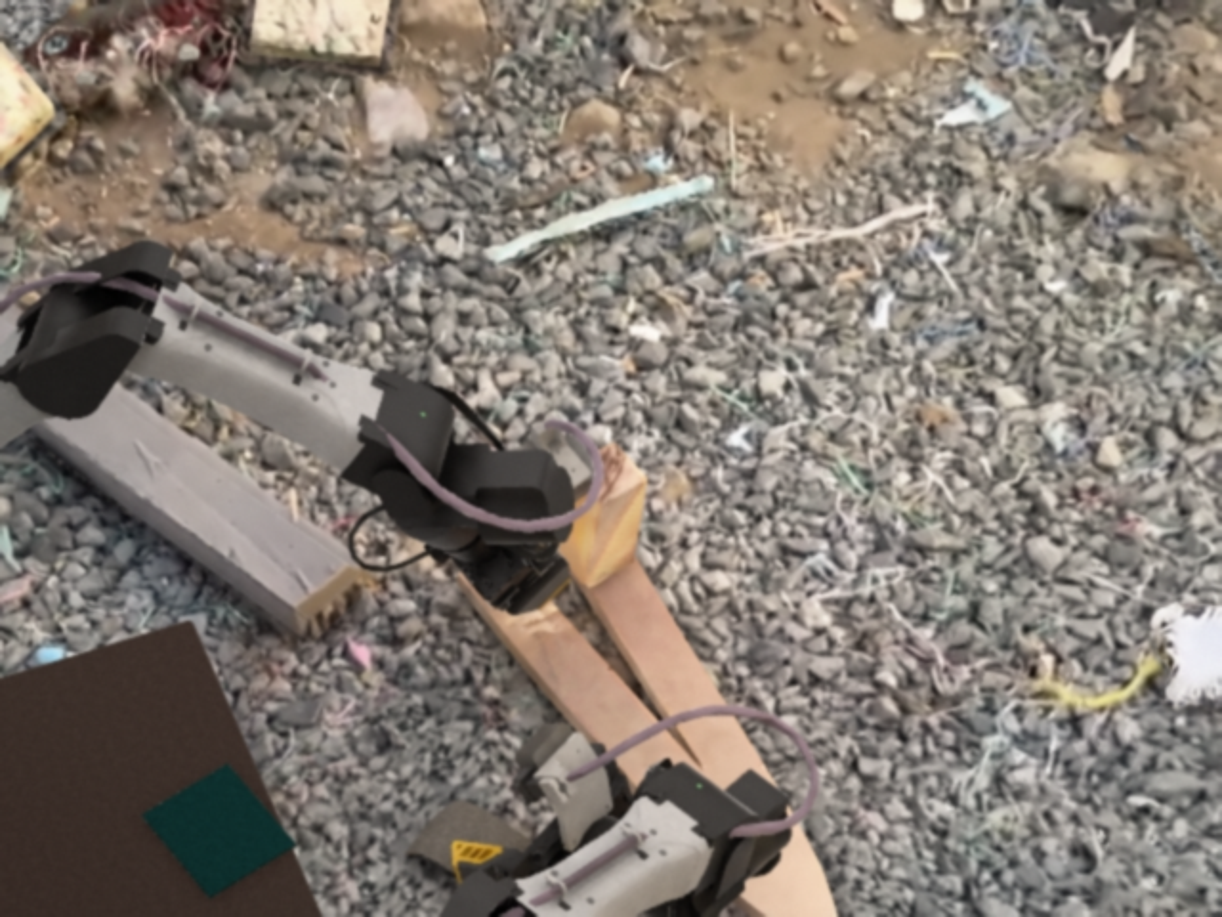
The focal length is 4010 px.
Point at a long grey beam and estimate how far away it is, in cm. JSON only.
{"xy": [189, 503], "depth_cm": 320.6}
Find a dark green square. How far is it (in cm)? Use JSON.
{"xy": [218, 820], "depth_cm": 267.0}
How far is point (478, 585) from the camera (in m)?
3.057
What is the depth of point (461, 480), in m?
2.940
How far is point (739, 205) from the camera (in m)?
3.482
